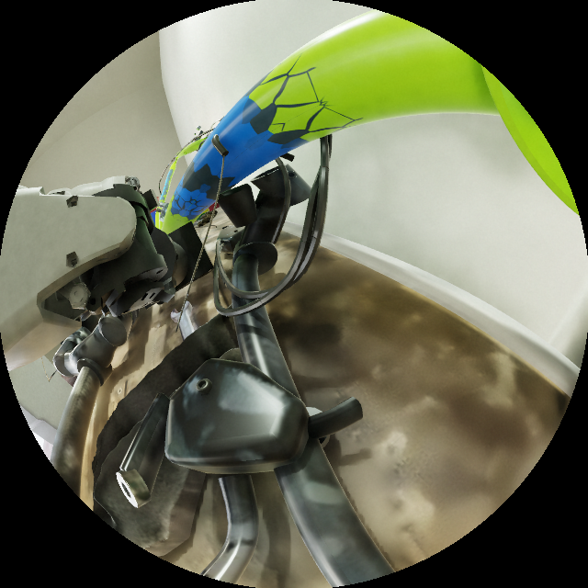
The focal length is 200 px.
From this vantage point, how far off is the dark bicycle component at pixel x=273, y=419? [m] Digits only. 0.058
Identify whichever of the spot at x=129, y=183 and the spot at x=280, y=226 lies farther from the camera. spot at x=129, y=183
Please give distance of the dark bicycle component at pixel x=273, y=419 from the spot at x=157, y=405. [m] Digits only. 0.053
